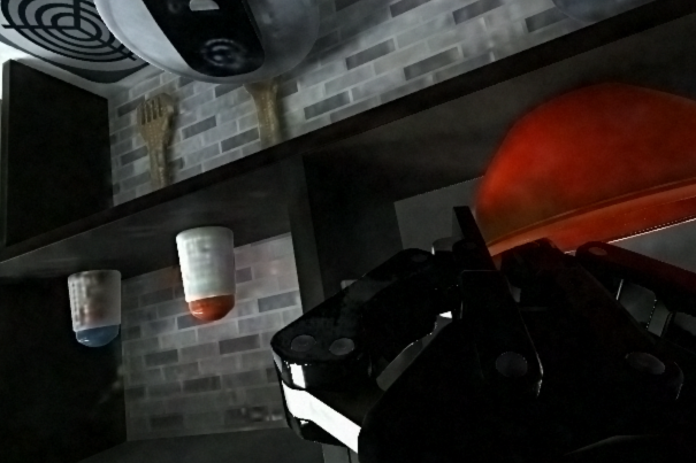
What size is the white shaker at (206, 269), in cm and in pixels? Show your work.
Actual span ≈ 6.1 cm
Edge pixels: (204, 227), (210, 321)
Span in pixels = √((210 − 204)² + (321 − 227)²) = 94 px
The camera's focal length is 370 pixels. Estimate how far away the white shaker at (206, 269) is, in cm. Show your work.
Depth = focal length × actual span / span in pixels = 370 × 6.1 / 94 = 24.0 cm
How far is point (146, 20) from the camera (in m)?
0.21
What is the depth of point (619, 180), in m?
0.11
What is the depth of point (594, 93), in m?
0.13
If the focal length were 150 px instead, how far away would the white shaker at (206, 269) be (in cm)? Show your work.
Depth = focal length × actual span / span in pixels = 150 × 6.1 / 94 = 9.7 cm
